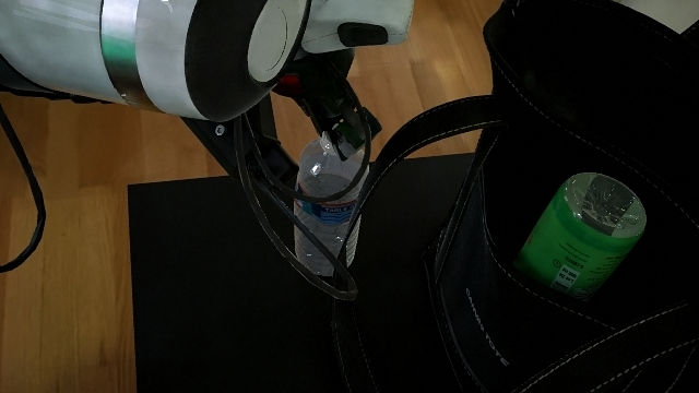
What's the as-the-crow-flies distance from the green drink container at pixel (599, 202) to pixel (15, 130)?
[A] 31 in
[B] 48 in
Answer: B
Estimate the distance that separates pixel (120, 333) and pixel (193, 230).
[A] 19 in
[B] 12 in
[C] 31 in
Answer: A
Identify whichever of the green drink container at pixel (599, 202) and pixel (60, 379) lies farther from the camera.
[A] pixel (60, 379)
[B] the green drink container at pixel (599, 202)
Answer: A
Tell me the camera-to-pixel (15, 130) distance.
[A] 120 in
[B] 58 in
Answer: B
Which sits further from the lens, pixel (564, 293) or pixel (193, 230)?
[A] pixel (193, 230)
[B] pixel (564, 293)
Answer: A
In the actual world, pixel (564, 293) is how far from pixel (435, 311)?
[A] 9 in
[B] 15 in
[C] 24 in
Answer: A
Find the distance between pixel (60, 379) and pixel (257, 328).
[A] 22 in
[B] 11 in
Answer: A
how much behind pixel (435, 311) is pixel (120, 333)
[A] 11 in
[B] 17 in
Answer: B
